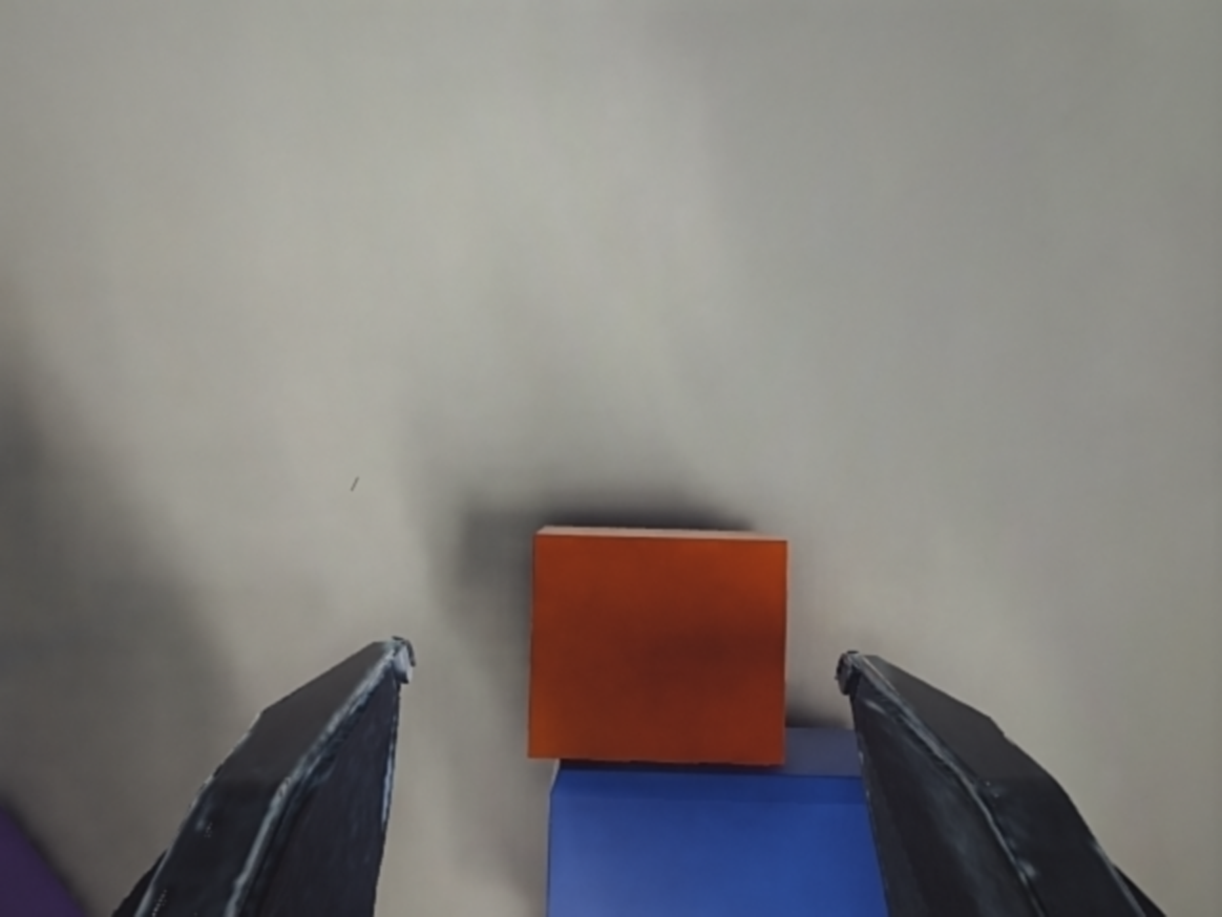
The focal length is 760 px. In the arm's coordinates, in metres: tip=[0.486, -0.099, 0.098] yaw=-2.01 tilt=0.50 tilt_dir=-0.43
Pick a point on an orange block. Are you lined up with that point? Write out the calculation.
Orange block: at (715, 616)
Where the gripper would land: (628, 647)
Error right in the picture ≈ 0.010 m
Error up in the picture ≈ 0.004 m
Picture right, in the arm's axes = (cos(yaw), sin(yaw)) = (cos(-2.01), sin(-2.01)) = (-0.425, -0.905)
Picture up, in the arm's axes = (-sin(yaw), cos(yaw)) = (0.905, -0.425)
Move = error right · picture right + error up · picture up = 0.010 · (-0.425, -0.905) + 0.004 · (0.905, -0.425) = (-0.001, -0.011) m
Target = tip + move = (0.486, -0.099) + (-0.001, -0.011) = (0.485, -0.110) m
Distance to move = √((-0.001)² + (-0.011)²) = 0.011 m
Lined up (within 0.02 m)? 0.011 < 0.02, so yes
